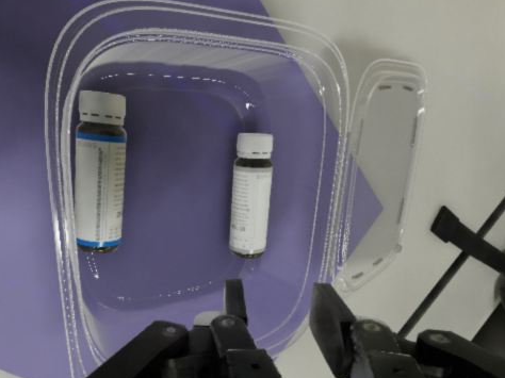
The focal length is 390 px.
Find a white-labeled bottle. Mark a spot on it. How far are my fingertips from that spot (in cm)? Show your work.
Where the fingertips would meet: at (273, 300), depth ≈ 17.1 cm
White-labeled bottle: at (259, 185), depth ≈ 23.6 cm
Ahead = object depth − fingertip depth = 23.6 − 17.1 = 6.5 cm
Right of the fingertips ≈ 0.3 cm
Down from the fingertips ≈ -6.1 cm
Straight-line distance = √(ahead² + right² + down²) = √(6.5² + 0.3² + (-6.1)²) = 8.9 cm
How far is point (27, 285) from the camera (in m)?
0.211
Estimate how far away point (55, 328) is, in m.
0.227
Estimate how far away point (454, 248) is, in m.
0.438
